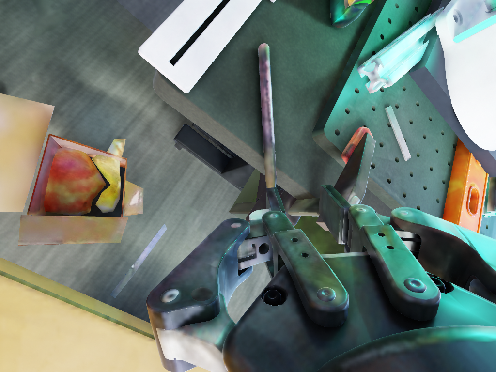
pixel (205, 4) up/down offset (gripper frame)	up: 5.0 inches
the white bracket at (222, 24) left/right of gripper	left
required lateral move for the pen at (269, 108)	left
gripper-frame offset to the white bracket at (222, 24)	left: 2.0 inches, then up: 4.4 inches, then forward: 3.0 inches
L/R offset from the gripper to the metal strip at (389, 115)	right: 4.4 inches
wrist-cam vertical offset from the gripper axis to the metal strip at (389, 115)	up: 1.6 inches
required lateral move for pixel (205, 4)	left
